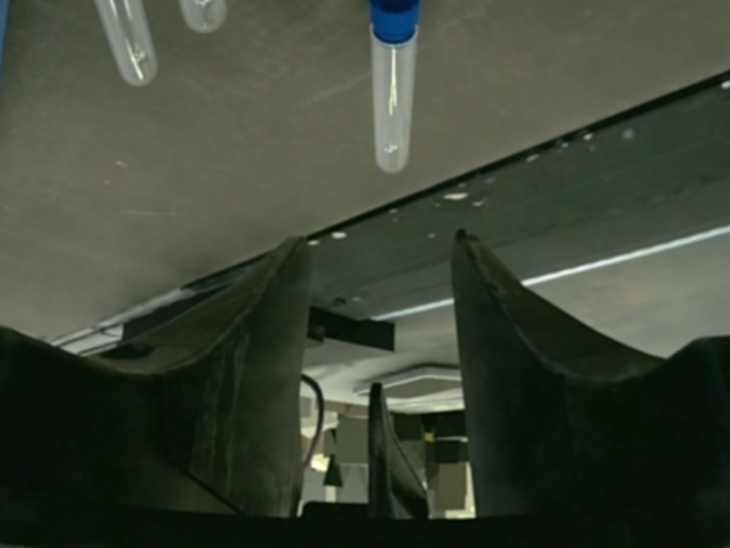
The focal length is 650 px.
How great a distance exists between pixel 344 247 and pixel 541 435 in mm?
251

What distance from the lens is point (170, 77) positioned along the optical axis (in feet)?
0.625

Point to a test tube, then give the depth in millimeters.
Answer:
(389,120), 190 millimeters

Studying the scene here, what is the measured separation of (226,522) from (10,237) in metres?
0.363

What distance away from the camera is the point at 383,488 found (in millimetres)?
243

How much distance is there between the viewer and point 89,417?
0.051m

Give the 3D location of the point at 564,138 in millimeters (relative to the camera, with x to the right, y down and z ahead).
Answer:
(69, -47, 216)

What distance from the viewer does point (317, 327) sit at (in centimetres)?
41.0

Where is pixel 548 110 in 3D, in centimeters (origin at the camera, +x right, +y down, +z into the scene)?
(6.0, -5.3, 20.2)

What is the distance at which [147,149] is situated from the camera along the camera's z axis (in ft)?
0.775

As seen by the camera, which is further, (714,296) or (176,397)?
(714,296)

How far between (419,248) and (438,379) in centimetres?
33.3

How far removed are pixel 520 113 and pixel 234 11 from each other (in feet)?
0.322

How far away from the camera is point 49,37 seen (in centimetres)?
16.9

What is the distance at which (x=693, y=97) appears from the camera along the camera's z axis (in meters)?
0.183

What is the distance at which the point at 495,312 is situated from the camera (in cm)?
10.1

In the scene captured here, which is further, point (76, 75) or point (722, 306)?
point (722, 306)

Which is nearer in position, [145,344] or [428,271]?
[145,344]
